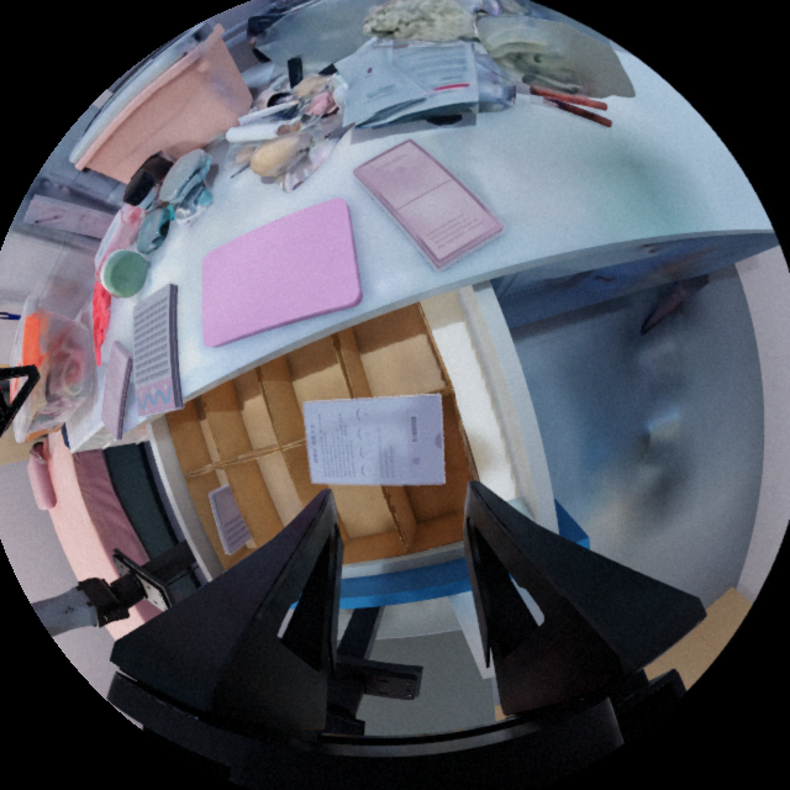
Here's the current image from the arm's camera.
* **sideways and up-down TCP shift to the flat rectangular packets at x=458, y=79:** 3 in to the right, 12 in up.
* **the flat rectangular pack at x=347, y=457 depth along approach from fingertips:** 7 in.
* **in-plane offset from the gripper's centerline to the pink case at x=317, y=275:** 2 in to the left, 3 in up.
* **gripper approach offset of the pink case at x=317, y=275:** 7 in.
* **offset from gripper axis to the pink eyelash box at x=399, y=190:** 0 in to the right, 6 in up.
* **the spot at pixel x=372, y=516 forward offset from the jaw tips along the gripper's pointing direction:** 9 in.
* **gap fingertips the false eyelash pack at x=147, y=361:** 14 in.
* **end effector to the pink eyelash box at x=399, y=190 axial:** 8 in.
